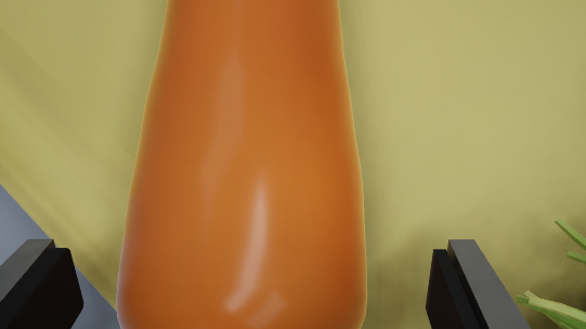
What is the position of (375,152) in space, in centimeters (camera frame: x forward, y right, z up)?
(10.9, 1.9, 0.3)

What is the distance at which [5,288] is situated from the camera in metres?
0.068

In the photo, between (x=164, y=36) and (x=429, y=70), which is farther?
(x=429, y=70)

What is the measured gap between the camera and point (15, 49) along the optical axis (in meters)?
0.129

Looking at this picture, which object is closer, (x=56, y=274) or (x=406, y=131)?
(x=56, y=274)

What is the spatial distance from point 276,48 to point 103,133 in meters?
0.063

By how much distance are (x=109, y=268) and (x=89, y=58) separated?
0.056 metres

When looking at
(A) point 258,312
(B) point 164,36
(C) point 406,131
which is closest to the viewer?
(A) point 258,312

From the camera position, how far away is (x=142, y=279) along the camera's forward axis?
0.237ft

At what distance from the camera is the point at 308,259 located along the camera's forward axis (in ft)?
0.232

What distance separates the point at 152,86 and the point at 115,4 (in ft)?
0.173

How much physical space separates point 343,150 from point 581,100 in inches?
2.35

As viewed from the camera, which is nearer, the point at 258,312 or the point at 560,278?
the point at 258,312

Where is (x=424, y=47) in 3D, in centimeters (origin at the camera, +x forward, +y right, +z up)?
(11.0, 3.0, 2.7)

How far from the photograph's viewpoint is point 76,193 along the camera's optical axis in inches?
4.41

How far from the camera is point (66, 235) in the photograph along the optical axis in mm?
104

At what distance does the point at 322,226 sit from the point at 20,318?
1.68 inches

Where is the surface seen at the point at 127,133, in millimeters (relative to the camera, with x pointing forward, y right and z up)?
(120, -41, 8)

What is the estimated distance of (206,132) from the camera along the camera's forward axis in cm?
7.4

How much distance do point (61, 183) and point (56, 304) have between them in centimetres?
4.5

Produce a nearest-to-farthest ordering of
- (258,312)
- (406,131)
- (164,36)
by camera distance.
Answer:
(258,312)
(164,36)
(406,131)

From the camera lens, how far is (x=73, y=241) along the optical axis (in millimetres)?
103

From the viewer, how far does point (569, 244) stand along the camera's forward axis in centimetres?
10.0
